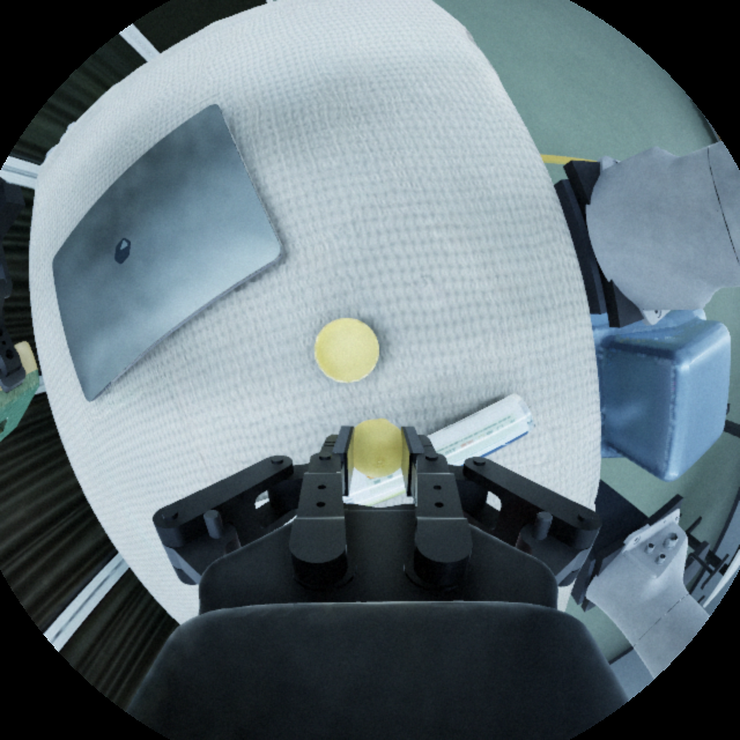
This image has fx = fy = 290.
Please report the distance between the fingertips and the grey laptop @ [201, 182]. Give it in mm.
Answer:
260 millimetres
